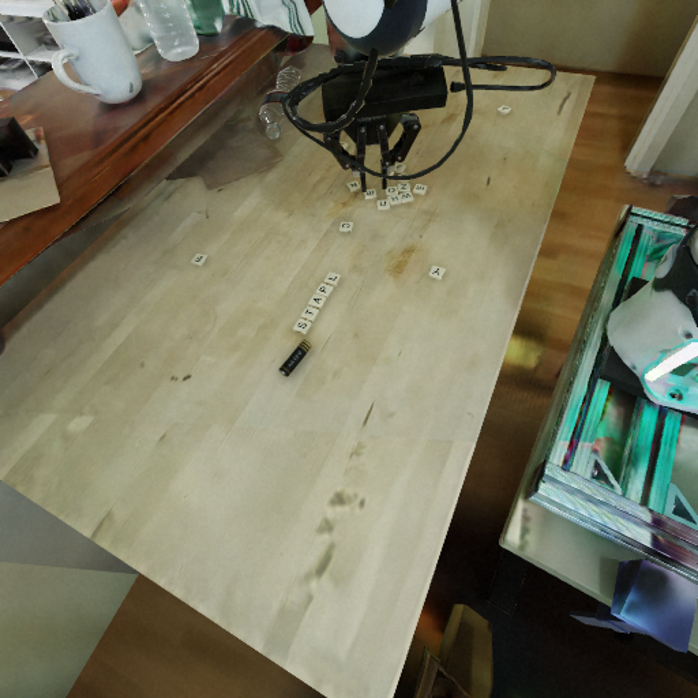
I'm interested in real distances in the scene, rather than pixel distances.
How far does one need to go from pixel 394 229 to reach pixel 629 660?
1.246m

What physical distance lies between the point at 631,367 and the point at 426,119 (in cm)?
57.0

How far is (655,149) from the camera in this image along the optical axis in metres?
1.887

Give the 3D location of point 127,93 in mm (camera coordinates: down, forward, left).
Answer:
(-351, 553, 305)

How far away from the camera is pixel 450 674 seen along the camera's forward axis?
818mm

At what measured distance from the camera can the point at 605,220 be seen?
1.836m

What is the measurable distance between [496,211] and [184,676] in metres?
1.382

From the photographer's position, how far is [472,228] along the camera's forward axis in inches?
23.56

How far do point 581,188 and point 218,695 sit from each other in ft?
7.952

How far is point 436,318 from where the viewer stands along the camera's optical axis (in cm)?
51.9

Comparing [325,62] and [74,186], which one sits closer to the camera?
[74,186]

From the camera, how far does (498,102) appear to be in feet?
2.519

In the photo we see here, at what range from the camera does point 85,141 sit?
1.724ft

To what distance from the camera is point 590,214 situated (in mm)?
1863

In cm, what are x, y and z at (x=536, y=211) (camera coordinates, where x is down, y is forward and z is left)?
(-20.6, 60.5, -28.2)

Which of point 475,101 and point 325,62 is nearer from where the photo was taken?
point 475,101

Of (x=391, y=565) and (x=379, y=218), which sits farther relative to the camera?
(x=379, y=218)
